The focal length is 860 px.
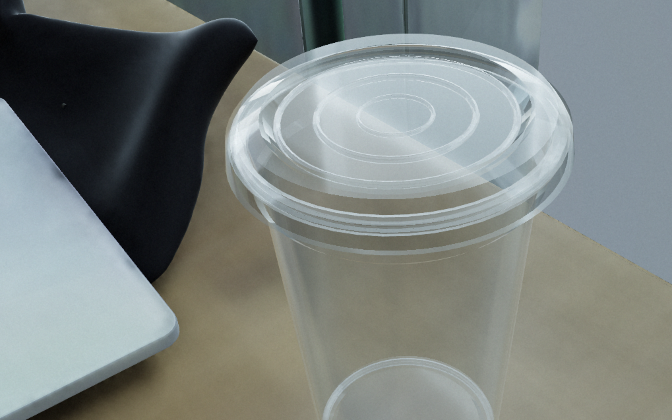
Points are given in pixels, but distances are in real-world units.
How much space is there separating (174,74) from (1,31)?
5.51 inches

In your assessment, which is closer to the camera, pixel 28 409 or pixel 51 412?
pixel 28 409

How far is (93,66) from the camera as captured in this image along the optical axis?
0.421 meters

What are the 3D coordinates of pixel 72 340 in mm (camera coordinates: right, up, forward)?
(-89, -44, 289)

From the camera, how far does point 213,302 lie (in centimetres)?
32.8

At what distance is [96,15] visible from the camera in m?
0.553

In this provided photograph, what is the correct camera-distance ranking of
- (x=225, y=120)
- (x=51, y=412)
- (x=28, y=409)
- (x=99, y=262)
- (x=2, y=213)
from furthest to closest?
(x=225, y=120), (x=2, y=213), (x=99, y=262), (x=51, y=412), (x=28, y=409)

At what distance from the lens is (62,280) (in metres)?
0.313

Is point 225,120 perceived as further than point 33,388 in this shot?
Yes

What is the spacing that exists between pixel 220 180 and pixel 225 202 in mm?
17

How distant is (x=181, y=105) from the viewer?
1.157ft

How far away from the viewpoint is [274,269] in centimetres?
34.0

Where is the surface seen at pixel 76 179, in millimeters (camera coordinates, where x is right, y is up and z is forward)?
(-114, 14, 375)

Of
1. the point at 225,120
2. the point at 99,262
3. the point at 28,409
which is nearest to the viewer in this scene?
the point at 28,409

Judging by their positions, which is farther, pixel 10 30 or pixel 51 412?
pixel 10 30

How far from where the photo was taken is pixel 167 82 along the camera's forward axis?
0.361 metres

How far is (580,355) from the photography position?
293 mm

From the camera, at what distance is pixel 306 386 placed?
291 millimetres

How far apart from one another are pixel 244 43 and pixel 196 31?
22 millimetres

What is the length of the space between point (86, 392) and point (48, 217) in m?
0.081

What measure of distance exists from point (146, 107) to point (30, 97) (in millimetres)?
98

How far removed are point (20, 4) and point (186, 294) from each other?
227 millimetres

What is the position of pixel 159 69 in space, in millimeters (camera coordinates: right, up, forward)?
(-78, 62, 376)
